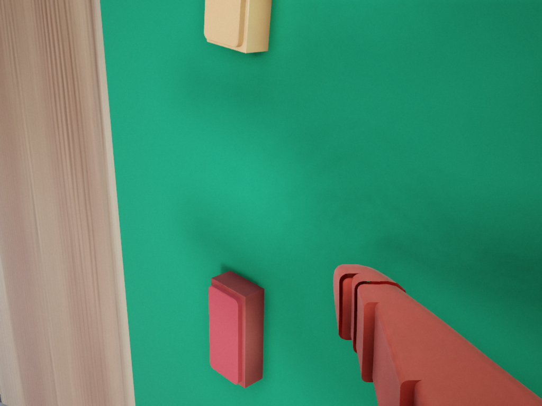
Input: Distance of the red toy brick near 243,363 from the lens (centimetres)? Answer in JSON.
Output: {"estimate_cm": 18.9}
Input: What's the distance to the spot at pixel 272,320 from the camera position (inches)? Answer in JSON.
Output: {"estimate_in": 7.3}
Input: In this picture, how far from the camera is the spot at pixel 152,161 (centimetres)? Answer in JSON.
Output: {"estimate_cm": 21.4}
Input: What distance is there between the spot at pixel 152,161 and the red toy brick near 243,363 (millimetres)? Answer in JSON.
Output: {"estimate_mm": 75}
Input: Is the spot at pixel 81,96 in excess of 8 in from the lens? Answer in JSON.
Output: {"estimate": true}
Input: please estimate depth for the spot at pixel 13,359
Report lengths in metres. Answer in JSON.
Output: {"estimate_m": 0.419}
